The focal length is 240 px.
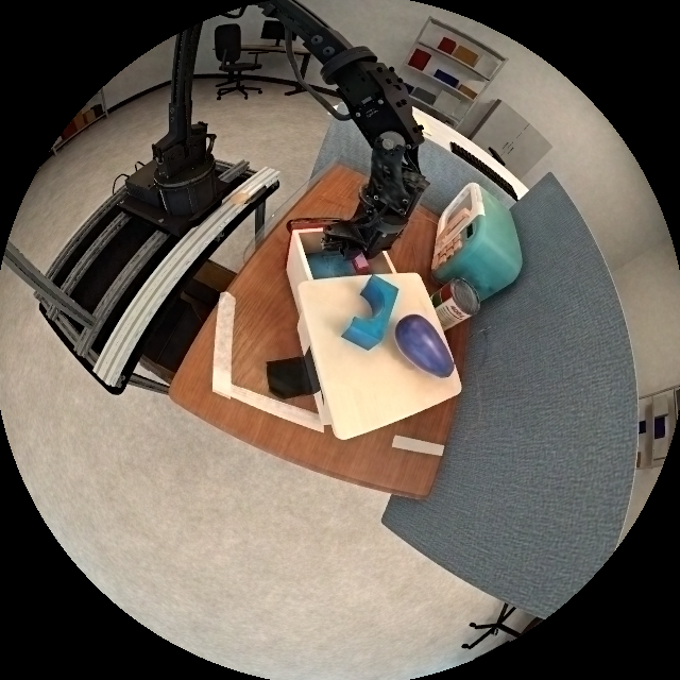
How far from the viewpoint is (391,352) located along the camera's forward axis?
0.227m

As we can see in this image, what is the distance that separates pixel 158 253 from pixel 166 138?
0.206 metres

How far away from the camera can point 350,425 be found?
0.638 ft

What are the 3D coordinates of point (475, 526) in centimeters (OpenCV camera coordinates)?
(16.2, 22.3, 19.1)

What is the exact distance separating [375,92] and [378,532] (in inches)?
50.37

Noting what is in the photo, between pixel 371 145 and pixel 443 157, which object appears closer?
pixel 371 145

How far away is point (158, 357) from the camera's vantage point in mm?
414

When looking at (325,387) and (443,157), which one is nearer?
(325,387)

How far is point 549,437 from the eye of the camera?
17.0 cm

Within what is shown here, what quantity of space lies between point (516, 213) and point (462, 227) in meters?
0.186

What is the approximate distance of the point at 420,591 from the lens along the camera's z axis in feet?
2.407

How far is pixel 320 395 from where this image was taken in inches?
10.27

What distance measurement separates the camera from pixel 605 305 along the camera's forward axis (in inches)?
5.72

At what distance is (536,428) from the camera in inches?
7.61

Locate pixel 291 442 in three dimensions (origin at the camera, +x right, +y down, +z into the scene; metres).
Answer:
(-0.059, 0.125, 0.270)

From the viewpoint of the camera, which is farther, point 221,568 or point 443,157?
point 221,568

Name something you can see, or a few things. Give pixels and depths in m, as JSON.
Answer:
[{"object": "purple eggplant", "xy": [413, 333], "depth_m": 0.197}, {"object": "blue arch block", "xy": [378, 294], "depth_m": 0.215}]

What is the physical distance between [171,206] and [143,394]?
0.846 m
